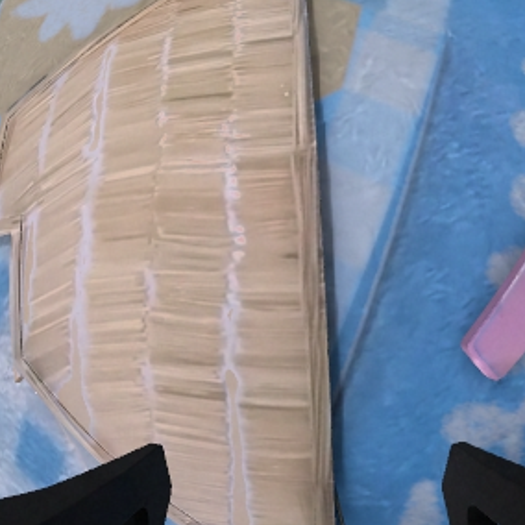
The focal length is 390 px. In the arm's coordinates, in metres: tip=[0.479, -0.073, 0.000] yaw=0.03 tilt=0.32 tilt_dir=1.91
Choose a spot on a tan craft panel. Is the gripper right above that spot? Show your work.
Tan craft panel: pixel (172, 274)
Where the gripper would land: (322, 397)
Offset right in the image ~ -0.062 m
Offset up in the image ~ 0.047 m
Image right, in the arm's axes = (cos(yaw), sin(yaw)) = (cos(0.03), sin(0.03)) = (1.000, 0.030)
Image up, in the arm's axes = (-sin(yaw), cos(yaw)) = (-0.030, 1.000)
Move = offset right * image right + offset up * image up = -0.062 * (1.000, 0.030) + 0.047 * (-0.030, 1.000) = (-0.063, 0.045) m
Goal = tip + move = (0.479, -0.073) + (-0.063, 0.045) = (0.416, -0.028) m
Length of the move = sqrt((-0.063)**2 + 0.045**2) = 0.077 m
Lined up (within 0.02 m)? 0.077 >= 0.02, so no
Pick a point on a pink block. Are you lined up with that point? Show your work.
Pink block: pixel (488, 335)
Where the gripper would land: (322, 397)
Offset right in the image ~ 0.064 m
Offset up in the image ~ 0.022 m
Image right, in the arm's axes = (cos(yaw), sin(yaw)) = (cos(0.03), sin(0.03)) = (1.000, 0.030)
Image up, in the arm's axes = (-sin(yaw), cos(yaw)) = (-0.030, 1.000)
Move = offset right * image right + offset up * image up = 0.064 * (1.000, 0.030) + 0.022 * (-0.030, 1.000) = (0.063, 0.024) m
Goal = tip + move = (0.479, -0.073) + (0.063, 0.024) = (0.542, -0.049) m
Length of the move = sqrt(0.063**2 + 0.024**2) = 0.067 m
Lined up (within 0.02 m)? 0.067 >= 0.02, so no
